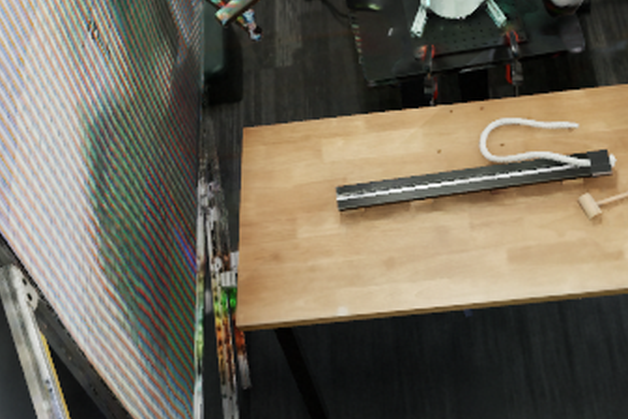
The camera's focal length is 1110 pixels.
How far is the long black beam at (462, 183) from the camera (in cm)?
268.6
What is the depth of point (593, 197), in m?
2.681
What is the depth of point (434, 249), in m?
2.658
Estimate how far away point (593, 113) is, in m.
2.835
